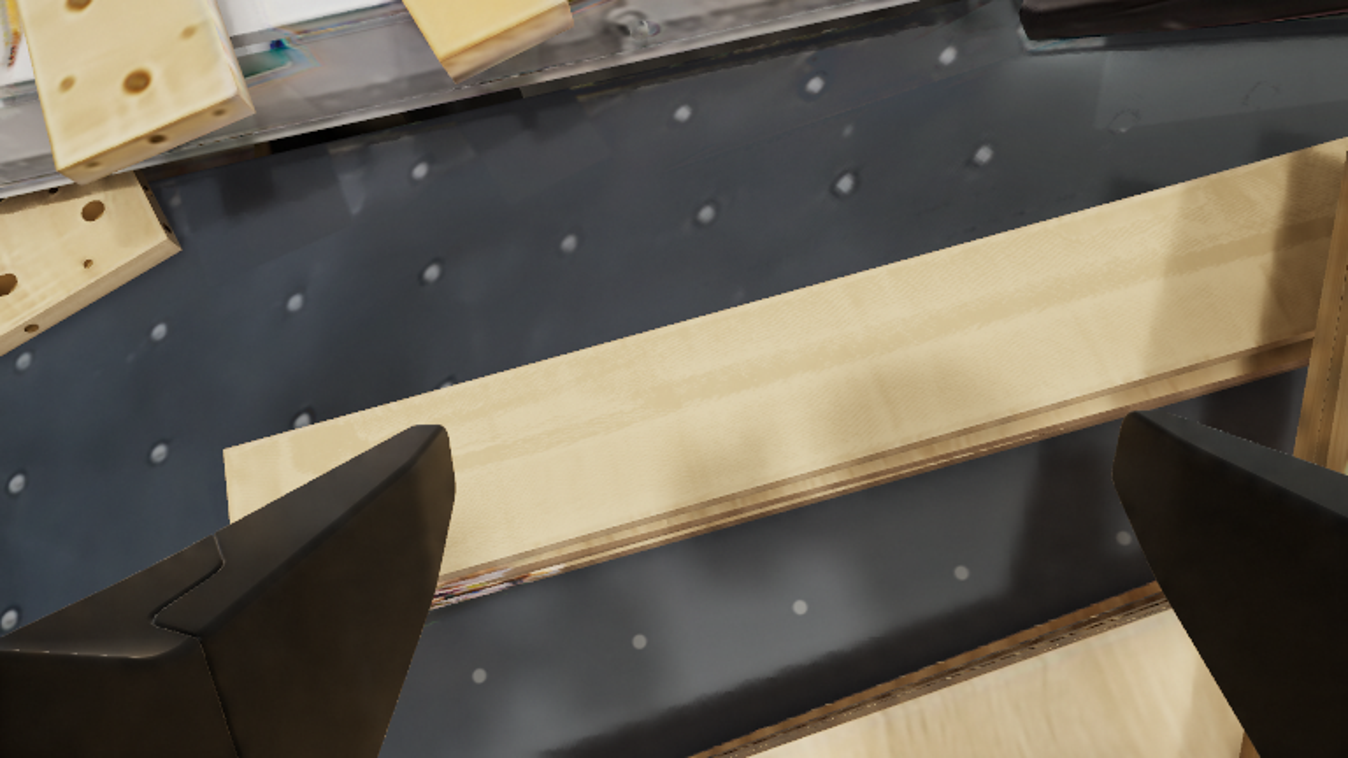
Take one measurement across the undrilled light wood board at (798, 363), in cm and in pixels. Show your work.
Physical size ≈ 9.1 cm
Edges: (779, 294), (828, 473)
Size in pixels = √((828 − 779)² + (473 − 294)²) = 186 px
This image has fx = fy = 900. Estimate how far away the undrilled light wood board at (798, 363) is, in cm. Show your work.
Depth = focal length × physical size / size in pixels = 900 × 9.1 / 186 = 44.0 cm
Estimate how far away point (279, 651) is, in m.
0.07
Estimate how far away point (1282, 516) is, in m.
0.09
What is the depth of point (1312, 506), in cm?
8.2
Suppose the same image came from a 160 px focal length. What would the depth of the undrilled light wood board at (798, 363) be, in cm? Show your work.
Depth = focal length × physical size / size in pixels = 160 × 9.1 / 186 = 7.8 cm
